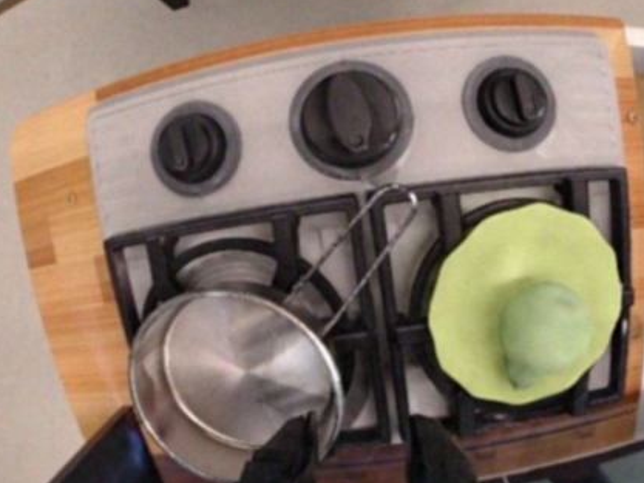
Comparing the spot at pixel (369, 164) with the green pear located at (542, 323), the nearer to the camera is the green pear located at (542, 323).
From the camera's viewpoint, the closer of the spot at pixel (533, 432) and the spot at pixel (555, 380) is the spot at pixel (555, 380).
Looking at the spot at pixel (637, 256) and the spot at pixel (518, 386), what sits nearer the lens is the spot at pixel (518, 386).
The spot at pixel (280, 165) and the knob located at (366, 114) differ in depth, and the closer of them is the knob located at (366, 114).
